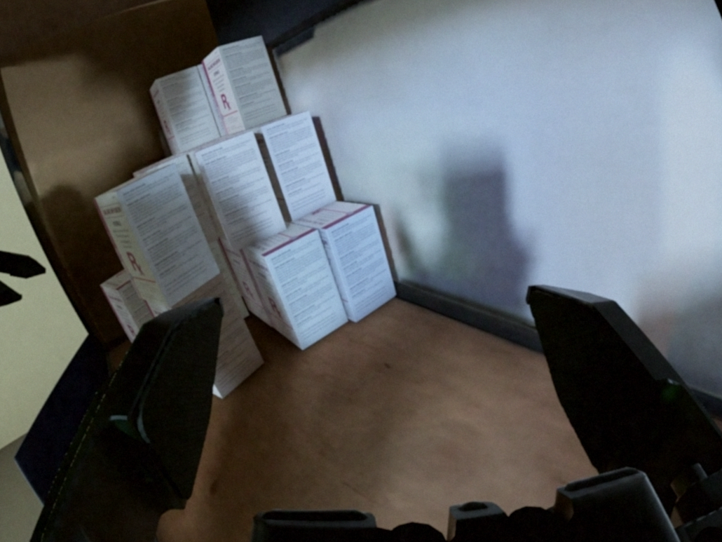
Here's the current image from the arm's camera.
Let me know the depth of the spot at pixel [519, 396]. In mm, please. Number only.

292

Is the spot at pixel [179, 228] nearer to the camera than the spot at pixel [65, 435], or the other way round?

spot at pixel [179, 228]

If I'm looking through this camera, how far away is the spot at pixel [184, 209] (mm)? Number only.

340

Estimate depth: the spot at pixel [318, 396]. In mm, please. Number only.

357

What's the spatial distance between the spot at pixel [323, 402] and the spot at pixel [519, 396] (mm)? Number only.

165

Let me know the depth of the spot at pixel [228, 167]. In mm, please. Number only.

390

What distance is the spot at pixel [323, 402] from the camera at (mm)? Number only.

348

